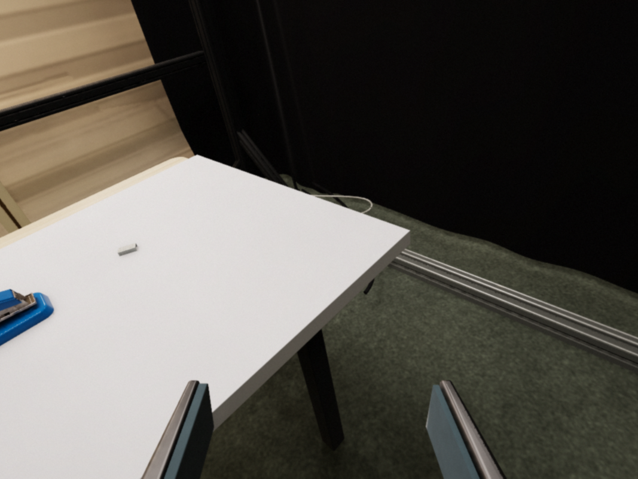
From where this photo was taken, how far away is the spot at (269, 135)? Answer in a sentence.
I'd say 1885mm.
What distance is there between the spot at (487, 51) and the spot at (368, 170)? Tell me briefly.
Around 645mm.
What's the 3D distance the spot at (269, 135) to the spot at (589, 287)? Tell me briefly.
About 1485mm.
How far from the camera would you say the spot at (487, 51) is? Tell me briefly.
About 1017mm.
